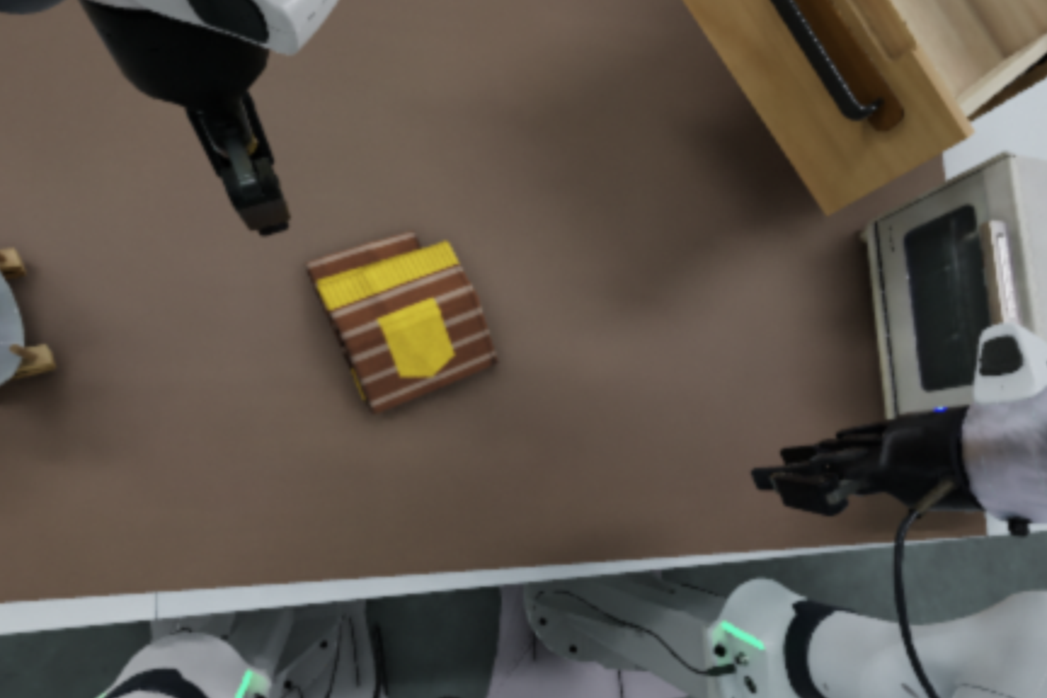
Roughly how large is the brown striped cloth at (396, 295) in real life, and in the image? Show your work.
Physical size ≈ 17.8 cm
Edges: (374, 242), (436, 387)
Apparent size = √((436 - 374)² + (387 - 242)²) = 158 px
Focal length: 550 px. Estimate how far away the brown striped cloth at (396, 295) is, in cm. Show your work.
Depth = focal length · physical size / apparent size = 550 · 17.8 / 158 = 62.0 cm
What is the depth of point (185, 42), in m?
0.237
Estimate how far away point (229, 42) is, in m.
0.248
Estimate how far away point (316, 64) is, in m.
0.638
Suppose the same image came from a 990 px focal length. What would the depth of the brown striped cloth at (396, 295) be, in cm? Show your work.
Depth = focal length · physical size / apparent size = 990 · 17.8 / 158 = 111.5 cm
